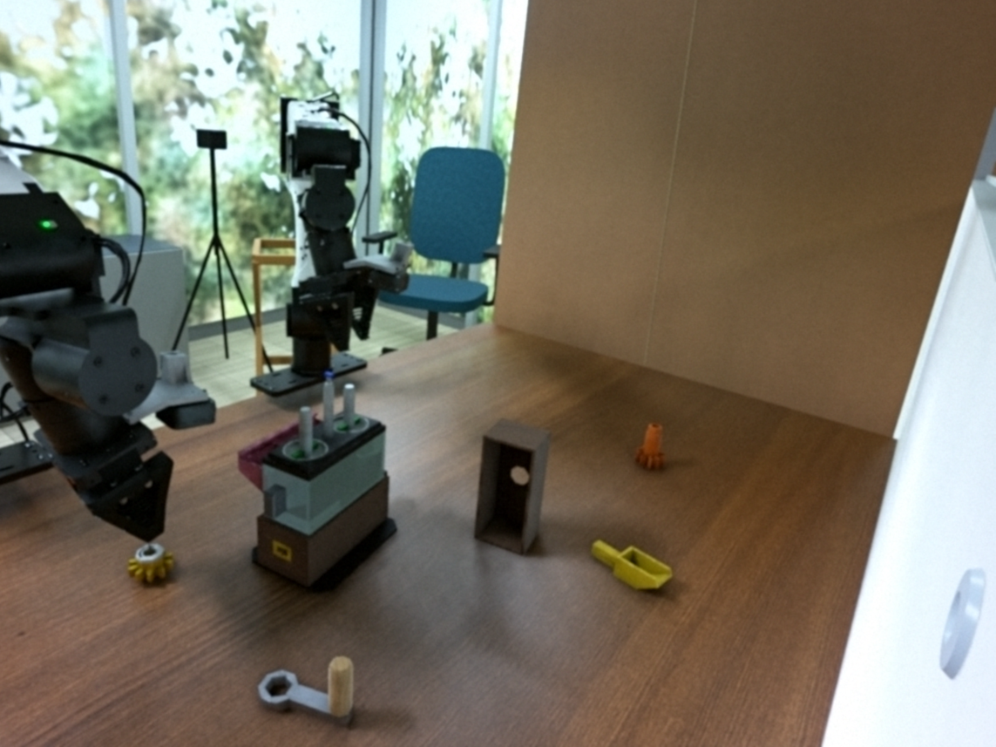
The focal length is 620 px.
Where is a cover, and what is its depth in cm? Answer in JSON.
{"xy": [504, 524], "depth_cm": 70.2}
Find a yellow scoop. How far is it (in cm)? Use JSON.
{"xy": [647, 574], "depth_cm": 60.6}
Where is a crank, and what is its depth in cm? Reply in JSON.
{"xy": [304, 699], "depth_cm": 46.6}
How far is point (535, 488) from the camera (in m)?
0.647
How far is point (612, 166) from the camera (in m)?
1.226
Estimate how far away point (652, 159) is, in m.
1.174
